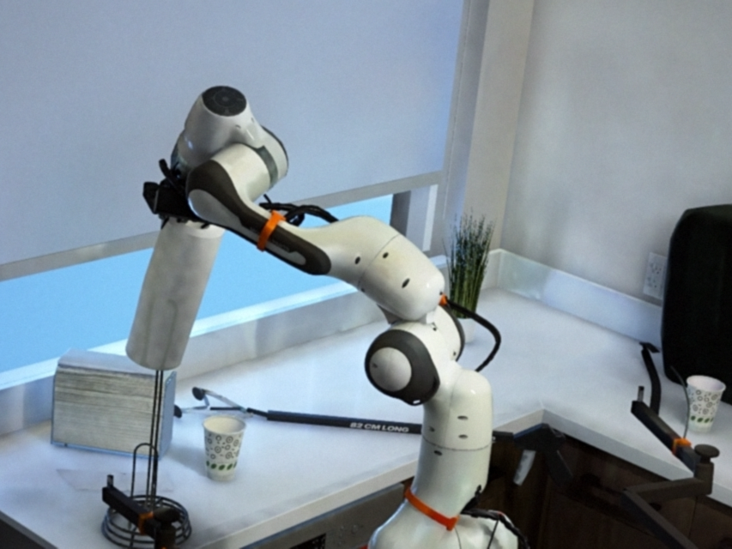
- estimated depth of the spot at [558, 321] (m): 4.31
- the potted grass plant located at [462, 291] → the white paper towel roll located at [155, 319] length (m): 1.37
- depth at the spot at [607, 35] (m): 4.16
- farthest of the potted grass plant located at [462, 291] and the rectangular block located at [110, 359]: potted grass plant
